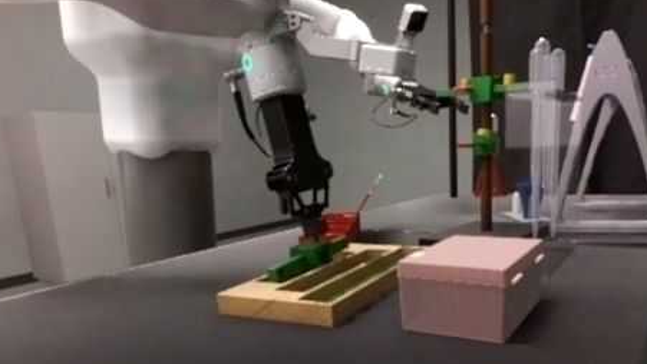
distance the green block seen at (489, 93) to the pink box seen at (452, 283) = 38 cm
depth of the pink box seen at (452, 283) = 35 cm
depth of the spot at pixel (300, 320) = 41 cm
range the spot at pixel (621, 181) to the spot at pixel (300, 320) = 106 cm
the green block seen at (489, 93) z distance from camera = 66 cm
